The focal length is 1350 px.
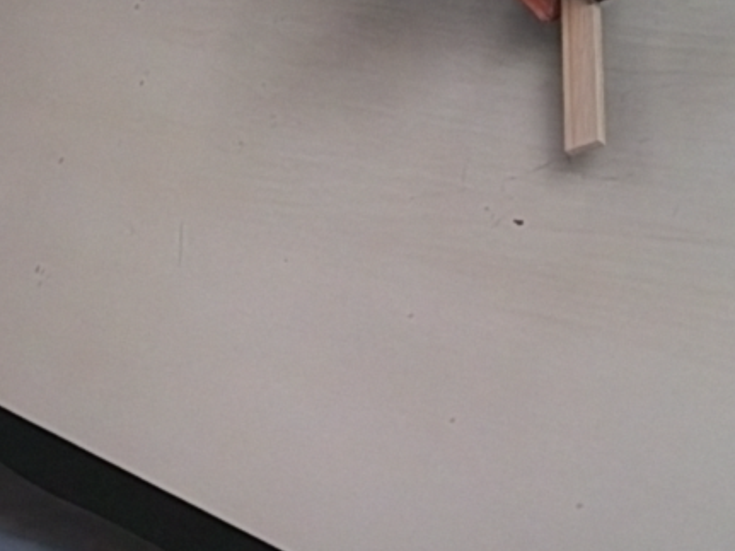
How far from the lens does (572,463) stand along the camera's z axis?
23.28 inches

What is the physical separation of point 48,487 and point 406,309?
1.368 m

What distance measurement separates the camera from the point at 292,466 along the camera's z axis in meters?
0.681

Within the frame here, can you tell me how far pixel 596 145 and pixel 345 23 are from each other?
21.7 cm

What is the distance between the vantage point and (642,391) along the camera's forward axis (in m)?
0.584

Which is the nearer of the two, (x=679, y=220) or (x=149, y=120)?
(x=679, y=220)

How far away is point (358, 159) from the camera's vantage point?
0.728 meters

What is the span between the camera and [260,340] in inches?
28.52

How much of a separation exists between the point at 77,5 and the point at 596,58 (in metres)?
0.454

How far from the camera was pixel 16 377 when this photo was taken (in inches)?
32.99

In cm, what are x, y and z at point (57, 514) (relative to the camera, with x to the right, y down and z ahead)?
(-37.5, 29.0, 160.5)

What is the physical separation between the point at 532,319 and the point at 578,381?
40 millimetres

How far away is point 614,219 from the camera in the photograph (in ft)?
2.041

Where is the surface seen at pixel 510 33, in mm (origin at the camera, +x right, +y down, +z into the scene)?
(72, -122, 696)

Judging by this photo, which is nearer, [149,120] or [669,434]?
[669,434]

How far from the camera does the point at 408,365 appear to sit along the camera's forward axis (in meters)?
0.660

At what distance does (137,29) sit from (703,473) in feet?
1.645

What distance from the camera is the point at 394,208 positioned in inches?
27.59

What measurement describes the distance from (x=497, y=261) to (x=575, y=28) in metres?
0.113

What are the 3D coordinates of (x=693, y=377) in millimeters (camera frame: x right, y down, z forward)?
(133, 42, 573)
